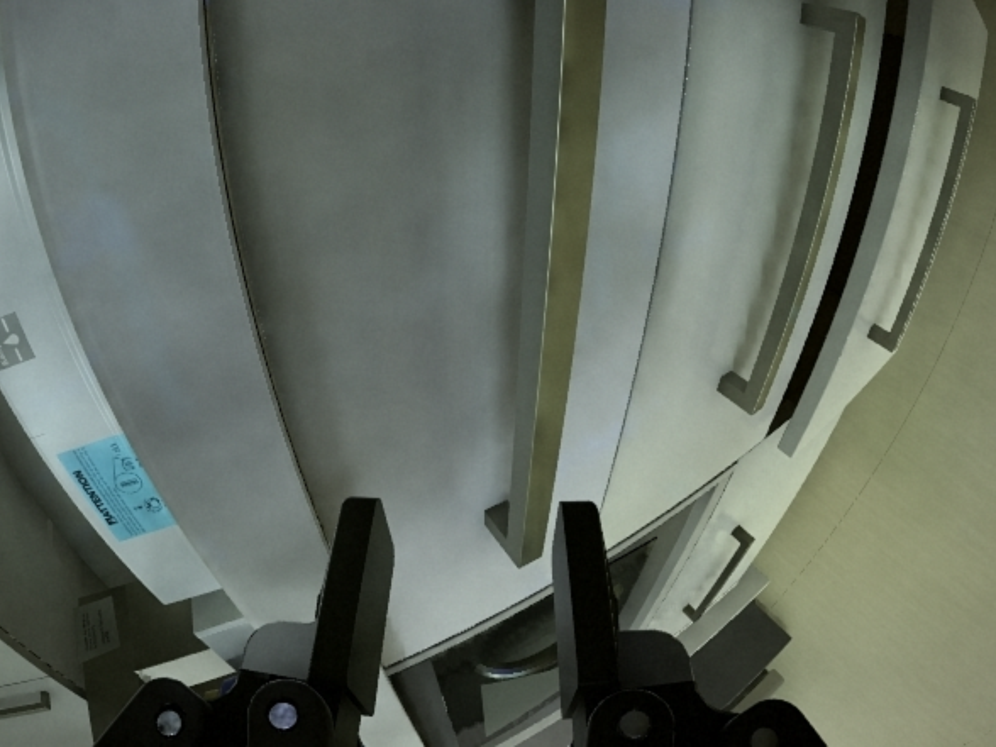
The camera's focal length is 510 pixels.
- State whether the drawer at <783, 34> appears left or right of the gripper.
- For the drawer at <783, 34>, it's right.
- Where does the spot at <268, 165> sit, left or right, with respect to the gripper?
- Confirmed: left.
- How much more forward travel do the fingers need to be level with the spot at <808, 392>? No need to be exact.
- Around 9 inches forward.
